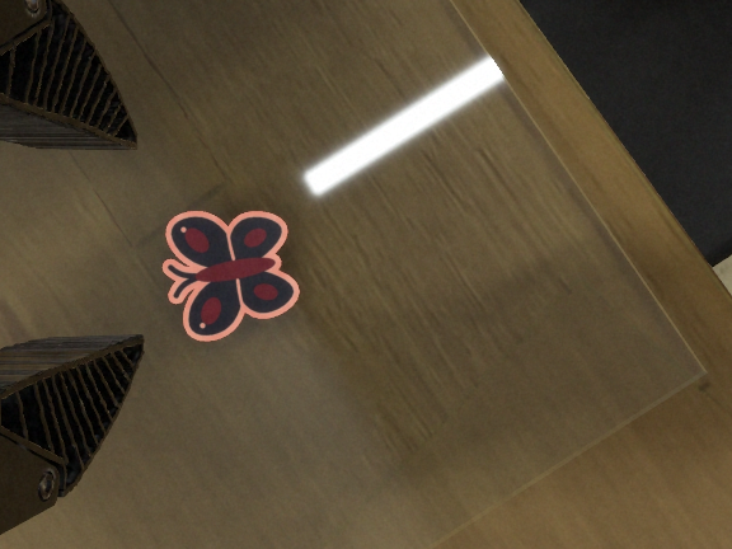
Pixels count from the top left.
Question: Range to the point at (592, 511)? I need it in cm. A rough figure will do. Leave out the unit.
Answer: 21

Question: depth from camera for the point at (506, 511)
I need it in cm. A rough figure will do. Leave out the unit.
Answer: 21

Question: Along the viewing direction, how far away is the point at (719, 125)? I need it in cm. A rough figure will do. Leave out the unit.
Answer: 68

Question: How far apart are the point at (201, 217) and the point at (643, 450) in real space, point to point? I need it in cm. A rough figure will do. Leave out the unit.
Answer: 14

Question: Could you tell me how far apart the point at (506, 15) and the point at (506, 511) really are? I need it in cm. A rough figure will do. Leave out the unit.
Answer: 14

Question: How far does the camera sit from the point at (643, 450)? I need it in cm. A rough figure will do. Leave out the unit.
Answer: 21

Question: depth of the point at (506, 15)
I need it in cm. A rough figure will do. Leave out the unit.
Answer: 20

